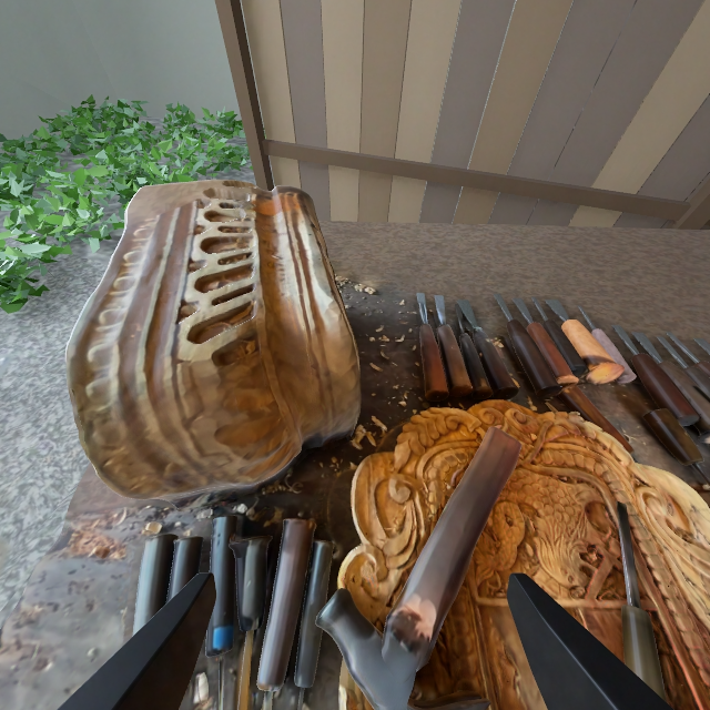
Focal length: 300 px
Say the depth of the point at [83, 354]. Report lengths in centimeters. approx. 22.6 centimeters
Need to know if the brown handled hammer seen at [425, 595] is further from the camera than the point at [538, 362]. no
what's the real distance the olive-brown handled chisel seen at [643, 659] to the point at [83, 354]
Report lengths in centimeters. approx. 48.0 centimeters
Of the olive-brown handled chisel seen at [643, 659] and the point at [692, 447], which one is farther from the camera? the point at [692, 447]
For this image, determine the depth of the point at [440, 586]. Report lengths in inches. approx. 9.5 inches
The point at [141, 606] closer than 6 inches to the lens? no
